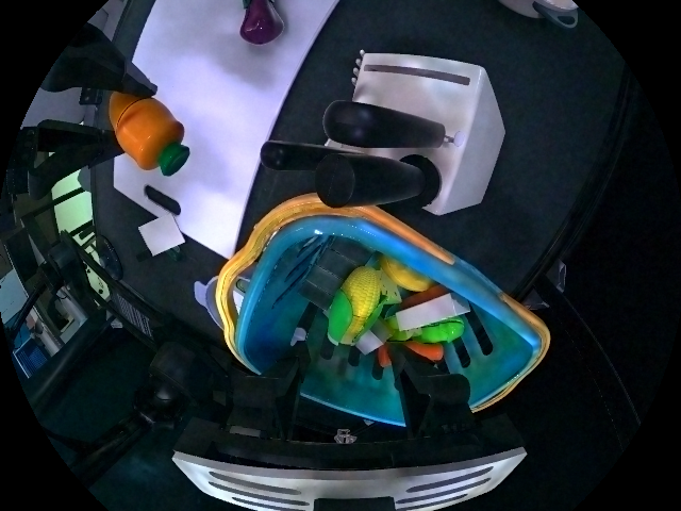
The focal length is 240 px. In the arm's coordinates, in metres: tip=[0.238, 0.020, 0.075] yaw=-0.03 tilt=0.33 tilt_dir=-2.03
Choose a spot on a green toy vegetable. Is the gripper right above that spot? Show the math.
Green toy vegetable: at (449, 328)
Spot straight below the gripper: (354, 315)
Error right in the image ≈ 0.101 m
Error up in the image ≈ -0.033 m
Image right, in the arm's axes = (cos(yaw), sin(yaw)) = (cos(-0.03), sin(-0.03)) = (1.000, -0.030)
Image up, in the arm's axes = (-sin(yaw), cos(yaw)) = (0.030, 1.000)
Move = error right · image right + error up · image up = 0.101 · (1.000, -0.030) + (-0.033) · (0.030, 1.000) = (0.100, -0.036) m
New position = tip + move = (0.238, 0.020) + (0.100, -0.036) = (0.338, -0.016) m
Distance to move = √(0.100² + (-0.036)²) = 0.106 m
Lined up (within 0.02 m)? 0.106 ≥ 0.02, so no
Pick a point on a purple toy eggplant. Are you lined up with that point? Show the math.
Purple toy eggplant: at (258, 12)
Spot straight below the gripper: (354, 315)
Error right in the image ≈ -0.092 m
Error up in the image ≈ 0.271 m
Image right, in the arm's axes = (cos(yaw), sin(yaw)) = (cos(-0.03), sin(-0.03)) = (1.000, -0.030)
Image up, in the arm's axes = (-sin(yaw), cos(yaw)) = (0.030, 1.000)
Move = error right · image right + error up · image up = -0.092 · (1.000, -0.030) + 0.271 · (0.030, 1.000) = (-0.084, 0.274) m
New position = tip + move = (0.238, 0.020) + (-0.084, 0.274) = (0.154, 0.294) m
Distance to move = √((-0.084)² + 0.274²) = 0.287 m
Lined up (within 0.02 m)? 0.287 ≥ 0.02, so no
